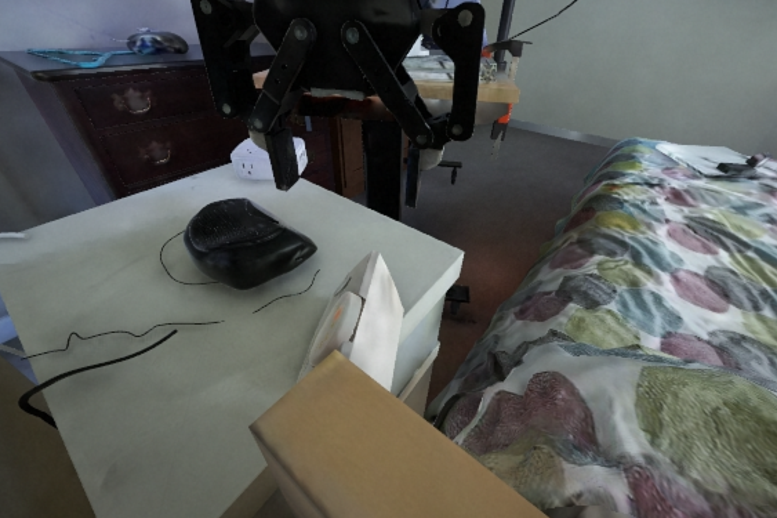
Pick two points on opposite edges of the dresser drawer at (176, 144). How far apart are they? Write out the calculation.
True size ≈ 14.3 cm
Edge pixels: (172, 123), (181, 169)
Apparent size = √((181 − 172)² + (169 − 123)²) = 47 px
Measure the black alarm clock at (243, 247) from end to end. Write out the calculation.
True size ≈ 11.6 cm
Edge pixels: (195, 215), (284, 274)
Apparent size = √((284 − 195)² + (274 − 215)²) = 107 px
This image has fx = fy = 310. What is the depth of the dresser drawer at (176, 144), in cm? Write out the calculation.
Depth = focal length × true size / apparent size = 310 × 14.3 / 47 = 94.3 cm
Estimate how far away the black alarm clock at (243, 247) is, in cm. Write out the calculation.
Depth = focal length × true size / apparent size = 310 × 11.6 / 107 = 33.6 cm
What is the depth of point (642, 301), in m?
0.68
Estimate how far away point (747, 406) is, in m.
0.25
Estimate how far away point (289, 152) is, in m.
0.20
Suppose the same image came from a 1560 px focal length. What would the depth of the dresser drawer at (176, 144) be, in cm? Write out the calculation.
Depth = focal length × true size / apparent size = 1560 × 14.3 / 47 = 474.6 cm
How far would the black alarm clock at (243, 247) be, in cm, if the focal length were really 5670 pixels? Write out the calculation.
Depth = focal length × true size / apparent size = 5670 × 11.6 / 107 = 614.7 cm
